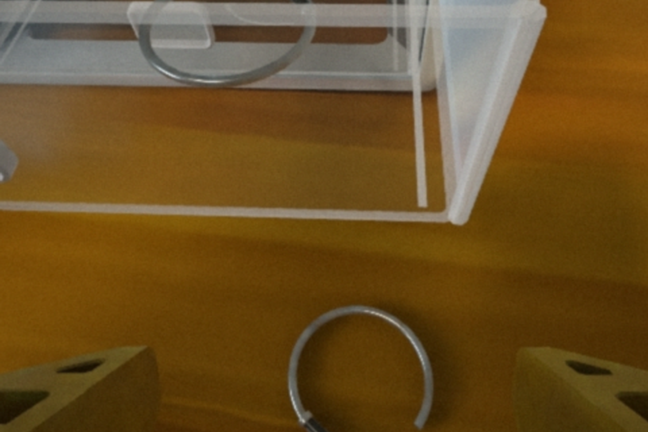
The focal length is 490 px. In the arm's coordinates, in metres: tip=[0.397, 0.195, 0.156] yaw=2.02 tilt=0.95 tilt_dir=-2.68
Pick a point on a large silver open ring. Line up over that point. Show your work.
Large silver open ring: pixel (427, 402)
Where the gripper would land: (343, 429)
Gap right in the picture: about 0.027 m
Gap up in the picture: about 0.008 m
Picture right, in the arm's axes = (cos(yaw), sin(yaw)) = (cos(2.02), sin(2.02)) = (-0.434, 0.901)
Picture up, in the arm's axes = (-sin(yaw), cos(yaw)) = (-0.901, -0.434)
Move = gap right * picture right + gap up * picture up = 0.027 * (-0.434, 0.901) + 0.008 * (-0.901, -0.434) = (-0.019, 0.021) m
Goal = tip + move = (0.397, 0.195) + (-0.019, 0.021) = (0.378, 0.216) m
Distance to move = sqrt((-0.019)^2 + 0.021^2) = 0.028 m
Lined up already (within 0.02 m)? 0.028 >= 0.02, so no
